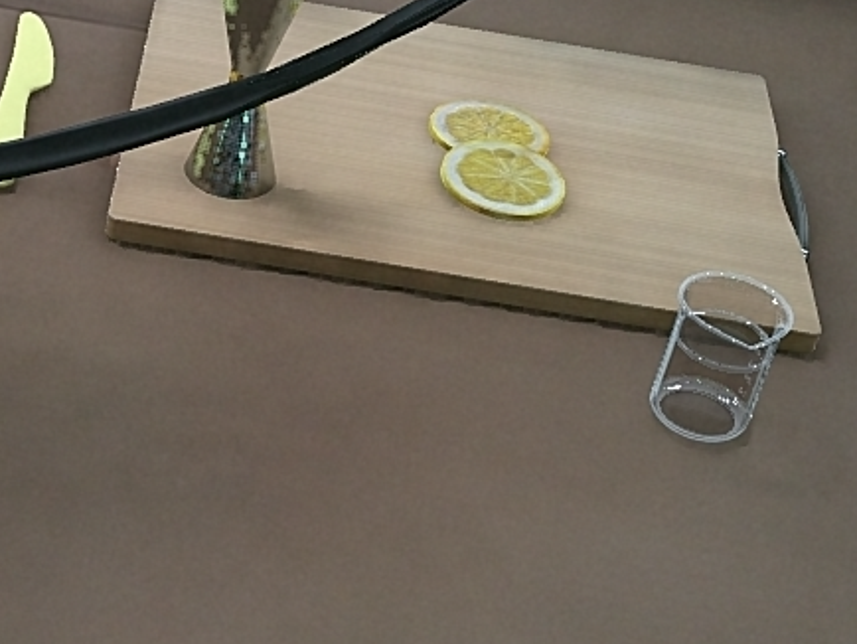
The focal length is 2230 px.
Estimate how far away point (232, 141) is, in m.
1.035
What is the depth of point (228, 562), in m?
0.867
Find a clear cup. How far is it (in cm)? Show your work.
Location: (713, 362)
Endpoints: (679, 433), (749, 276)
Apparent size = sqrt((749 - 679)**2 + (433 - 276)**2) = 172 px
Physical size ~ 7.3 cm
Distance from the camera = focal length * physical size / apparent size = 2230 * 7.3 / 172 = 94.6 cm
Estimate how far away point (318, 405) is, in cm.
95.1
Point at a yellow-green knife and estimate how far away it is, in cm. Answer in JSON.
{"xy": [20, 78], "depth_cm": 112.5}
